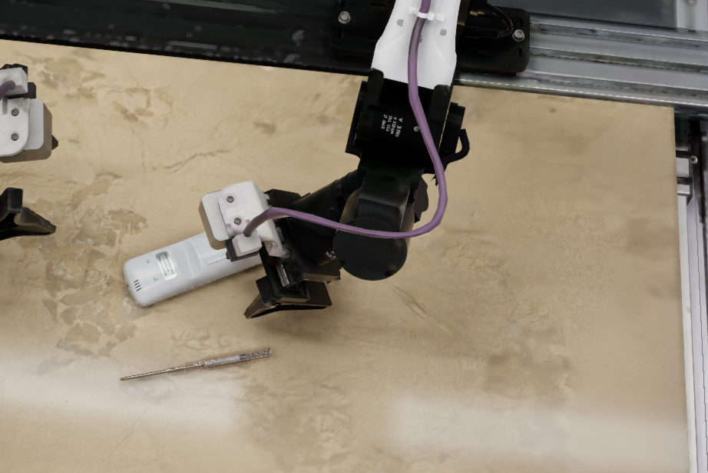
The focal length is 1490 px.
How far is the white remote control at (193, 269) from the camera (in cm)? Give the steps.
Actual size ≈ 4.5 cm
Edge pixels: (182, 240), (199, 286)
Apparent size = sqrt((199 - 182)^2 + (286 - 240)^2) = 49 px
Distance from the camera = focal length * actual size / apparent size = 1490 * 4.5 / 49 = 136.8 cm
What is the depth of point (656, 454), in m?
1.318
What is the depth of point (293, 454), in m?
1.287
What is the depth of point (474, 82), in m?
1.493
